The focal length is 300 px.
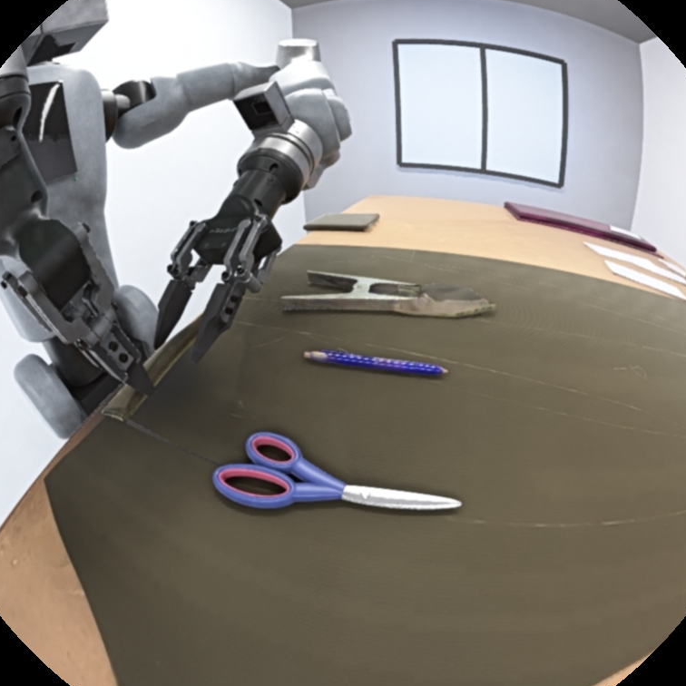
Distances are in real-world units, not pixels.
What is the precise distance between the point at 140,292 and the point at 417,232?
68.7 cm

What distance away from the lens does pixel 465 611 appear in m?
0.12

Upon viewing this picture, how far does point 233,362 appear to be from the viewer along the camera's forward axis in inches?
13.21

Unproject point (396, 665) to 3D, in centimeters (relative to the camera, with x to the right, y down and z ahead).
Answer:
(3.0, 18.0, 9.8)

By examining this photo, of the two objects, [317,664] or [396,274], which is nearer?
[317,664]

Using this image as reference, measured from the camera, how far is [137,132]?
332 millimetres

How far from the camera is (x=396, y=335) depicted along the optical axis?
366mm

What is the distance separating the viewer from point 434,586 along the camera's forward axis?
0.14 meters

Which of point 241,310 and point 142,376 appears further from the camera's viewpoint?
point 241,310

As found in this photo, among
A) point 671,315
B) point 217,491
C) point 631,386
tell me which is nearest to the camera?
point 217,491

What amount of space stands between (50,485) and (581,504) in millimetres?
481

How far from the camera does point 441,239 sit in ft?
2.38

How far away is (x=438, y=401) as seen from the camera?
27.2cm

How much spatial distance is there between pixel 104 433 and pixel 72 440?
5.3cm

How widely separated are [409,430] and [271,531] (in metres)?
0.14

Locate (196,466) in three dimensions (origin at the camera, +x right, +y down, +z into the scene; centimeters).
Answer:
(-12.3, 10.4, 21.9)

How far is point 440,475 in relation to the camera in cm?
20.8

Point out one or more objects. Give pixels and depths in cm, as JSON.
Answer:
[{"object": "long purple slab", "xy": [531, 212], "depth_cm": 101.3}, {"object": "blue handled scissors", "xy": [313, 486], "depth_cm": 19.5}, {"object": "blue pen", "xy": [356, 358], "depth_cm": 31.4}, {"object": "metal spring clamp", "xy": [364, 293], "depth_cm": 41.7}, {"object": "dark square slab", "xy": [355, 225], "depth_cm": 78.1}]
